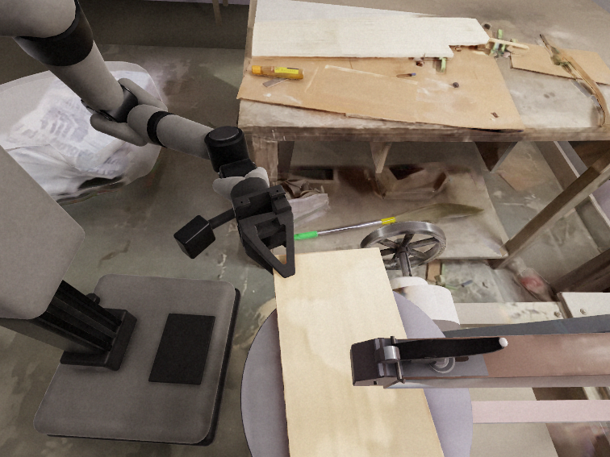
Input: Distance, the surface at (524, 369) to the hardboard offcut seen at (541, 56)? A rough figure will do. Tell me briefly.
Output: Best guess: 1.13 m.
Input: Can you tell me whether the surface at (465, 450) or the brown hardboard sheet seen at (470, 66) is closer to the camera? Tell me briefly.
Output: The closer one is the surface at (465, 450).
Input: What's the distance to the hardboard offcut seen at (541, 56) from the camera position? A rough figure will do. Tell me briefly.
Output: Depth: 0.94 m.
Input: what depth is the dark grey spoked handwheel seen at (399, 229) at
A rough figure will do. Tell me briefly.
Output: The dark grey spoked handwheel seen at (399, 229) sits about 0.48 m away.
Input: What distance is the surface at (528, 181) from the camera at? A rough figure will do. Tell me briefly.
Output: Depth: 1.68 m.
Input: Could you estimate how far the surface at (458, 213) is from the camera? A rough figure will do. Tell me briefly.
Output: That's 1.37 m.
